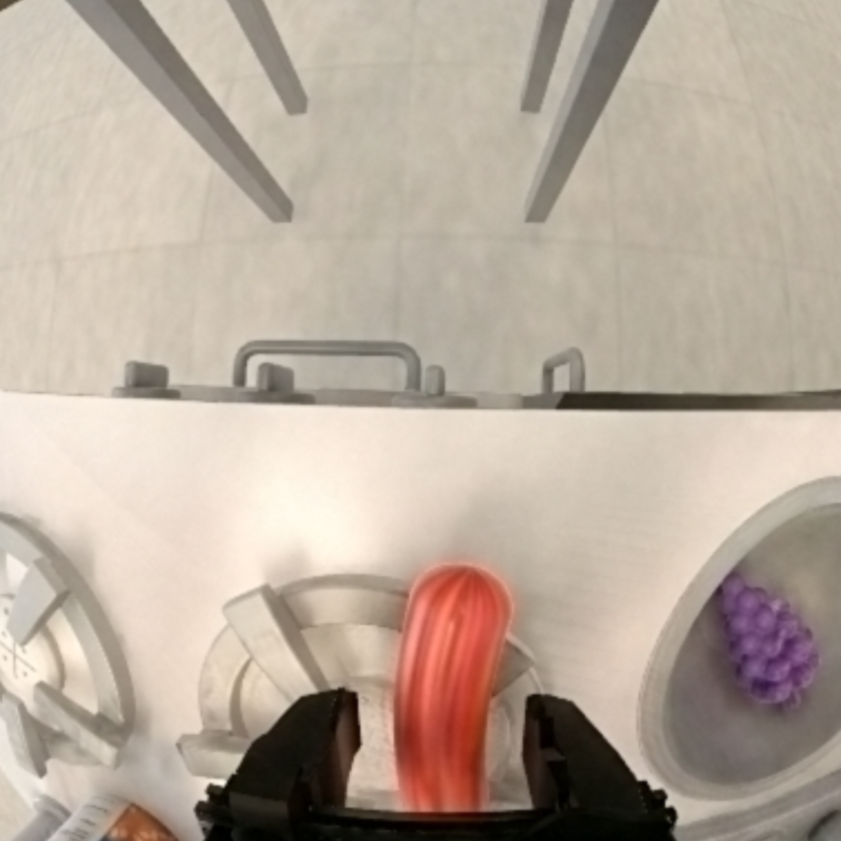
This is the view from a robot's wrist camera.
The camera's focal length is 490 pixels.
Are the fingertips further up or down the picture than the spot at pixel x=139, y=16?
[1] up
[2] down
2
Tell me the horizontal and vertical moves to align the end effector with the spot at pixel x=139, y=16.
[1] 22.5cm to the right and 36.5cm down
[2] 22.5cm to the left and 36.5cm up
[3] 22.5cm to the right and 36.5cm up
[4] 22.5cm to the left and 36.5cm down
2
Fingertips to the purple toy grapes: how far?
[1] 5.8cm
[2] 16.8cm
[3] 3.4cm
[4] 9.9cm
2
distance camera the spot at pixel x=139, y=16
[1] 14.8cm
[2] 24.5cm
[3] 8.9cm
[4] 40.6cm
2
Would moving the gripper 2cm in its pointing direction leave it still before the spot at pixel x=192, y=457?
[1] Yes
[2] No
1
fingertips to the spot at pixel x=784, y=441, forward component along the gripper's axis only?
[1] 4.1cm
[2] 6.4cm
1
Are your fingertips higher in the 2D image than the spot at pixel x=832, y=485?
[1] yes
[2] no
2
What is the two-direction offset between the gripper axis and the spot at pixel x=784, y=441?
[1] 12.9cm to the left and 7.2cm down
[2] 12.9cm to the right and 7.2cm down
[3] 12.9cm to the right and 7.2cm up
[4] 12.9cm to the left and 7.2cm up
3
